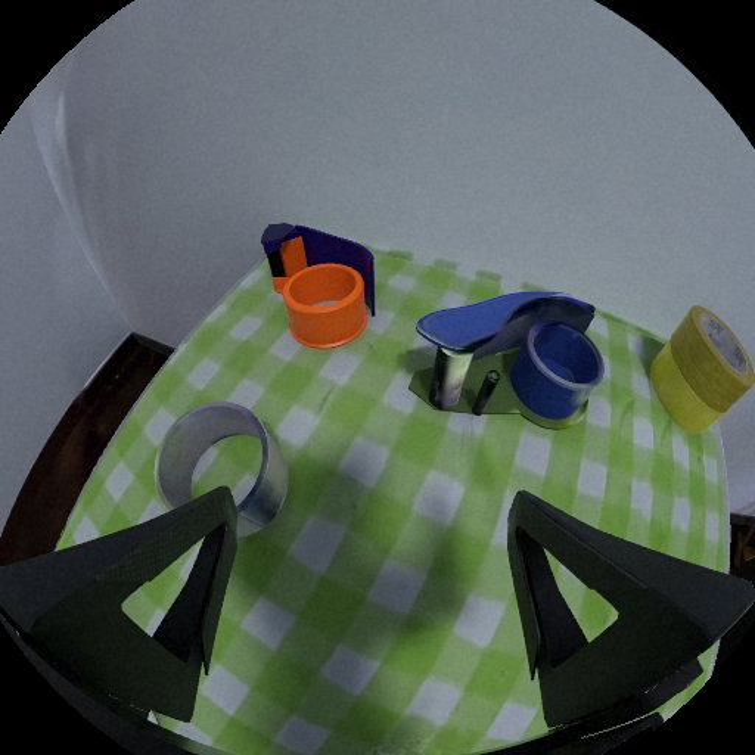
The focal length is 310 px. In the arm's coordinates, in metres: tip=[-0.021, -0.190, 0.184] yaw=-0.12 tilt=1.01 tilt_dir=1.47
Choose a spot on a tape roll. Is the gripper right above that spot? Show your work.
Tape roll: pixel (210, 416)
Where the gripper would land: (376, 545)
Offset right in the picture ≈ -0.117 m
Offset up in the picture ≈ 0.074 m
Picture right, in the arm's axes = (cos(yaw), sin(yaw)) = (cos(-0.12), sin(-0.12)) = (0.993, -0.120)
Picture up, in the arm's axes = (-sin(yaw), cos(yaw)) = (0.120, 0.993)
Move = offset right × picture right + offset up × picture up = -0.117 × (0.993, -0.120) + 0.074 × (0.120, 0.993) = (-0.107, 0.088) m
Target = tip + move = (-0.021, -0.190) + (-0.107, 0.088) = (-0.128, -0.102) m
Distance to move = √((-0.107)² + 0.088²) = 0.139 m
Lined up (within 0.02 m)? 0.139 ≥ 0.02, so no
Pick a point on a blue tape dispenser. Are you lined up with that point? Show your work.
Blue tape dispenser: pixel (565, 353)
Where the gripper would land: (376, 545)
Offset right in the picture ≈ 0.168 m
Offset up in the picture ≈ 0.142 m
Picture right, in the arm's axes = (cos(yaw), sin(yaw)) = (cos(-0.12), sin(-0.12)) = (0.993, -0.120)
Picture up, in the arm's axes = (-sin(yaw), cos(yaw)) = (0.120, 0.993)
Move = offset right × picture right + offset up × picture up = 0.168 × (0.993, -0.120) + 0.142 × (0.120, 0.993) = (0.184, 0.121) m
Target = tip + move = (-0.021, -0.190) + (0.184, 0.121) = (0.163, -0.069) m
Distance to move = √(0.184² + 0.121²) = 0.220 m
Lined up (within 0.02 m)? 0.220 ≥ 0.02, so no
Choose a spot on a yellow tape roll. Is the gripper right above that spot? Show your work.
Yellow tape roll: pixel (711, 366)
Where the gripper would land: (376, 545)
Offset right in the picture ≈ 0.302 m
Offset up in the picture ≈ 0.086 m
Picture right, in the arm's axes = (cos(yaw), sin(yaw)) = (cos(-0.12), sin(-0.12)) = (0.993, -0.120)
Picture up, in the arm's axes = (-sin(yaw), cos(yaw)) = (0.120, 0.993)
Move = offset right × picture right + offset up × picture up = 0.302 × (0.993, -0.120) + 0.086 × (0.120, 0.993) = (0.310, 0.049) m
Target = tip + move = (-0.021, -0.190) + (0.310, 0.049) = (0.289, -0.141) m
Distance to move = √(0.310² + 0.049²) = 0.314 m
Lined up (within 0.02 m)? 0.314 ≥ 0.02, so no
